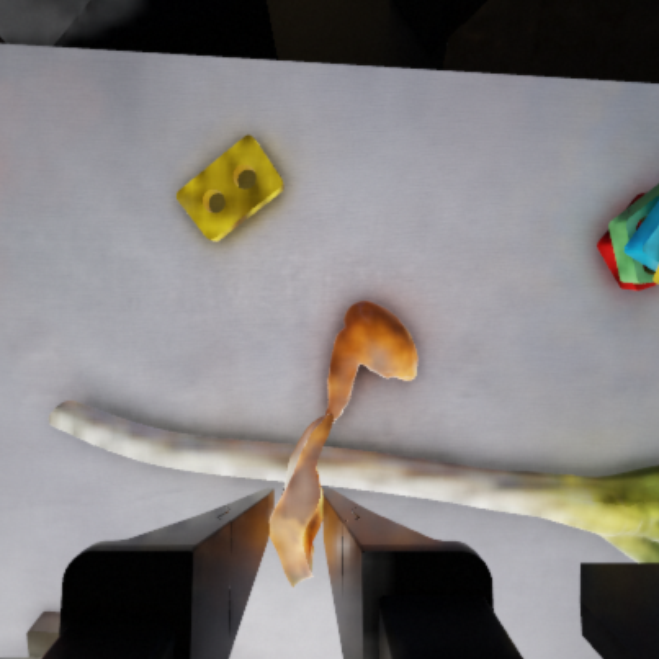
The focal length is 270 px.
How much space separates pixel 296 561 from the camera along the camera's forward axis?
12.6 cm

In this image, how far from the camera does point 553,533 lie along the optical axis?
20.9 centimetres

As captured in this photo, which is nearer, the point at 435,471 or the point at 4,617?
the point at 435,471

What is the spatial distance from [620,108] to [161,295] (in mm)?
263

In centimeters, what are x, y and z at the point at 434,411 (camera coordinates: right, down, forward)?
(6.5, 5.1, 17.8)

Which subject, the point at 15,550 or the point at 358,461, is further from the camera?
the point at 15,550

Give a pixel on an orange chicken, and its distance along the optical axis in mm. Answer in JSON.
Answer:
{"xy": [367, 327], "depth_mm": 139}

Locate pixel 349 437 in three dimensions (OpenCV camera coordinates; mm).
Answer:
(11, 70, 180)

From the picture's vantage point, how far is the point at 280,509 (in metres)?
0.12

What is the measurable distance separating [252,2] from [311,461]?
0.29 metres

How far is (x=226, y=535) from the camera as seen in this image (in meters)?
0.08

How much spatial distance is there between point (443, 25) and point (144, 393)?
749 mm

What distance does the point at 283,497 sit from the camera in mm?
117

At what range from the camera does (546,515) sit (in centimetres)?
17.4

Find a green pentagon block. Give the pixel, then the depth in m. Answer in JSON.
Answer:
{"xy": [645, 205], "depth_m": 0.136}

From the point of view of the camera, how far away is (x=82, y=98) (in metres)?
0.12

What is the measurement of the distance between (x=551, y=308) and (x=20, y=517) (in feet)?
1.24

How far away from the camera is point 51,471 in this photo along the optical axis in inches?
6.91

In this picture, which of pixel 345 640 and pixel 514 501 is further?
pixel 514 501

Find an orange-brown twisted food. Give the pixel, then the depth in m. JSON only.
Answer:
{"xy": [298, 515], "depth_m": 0.121}
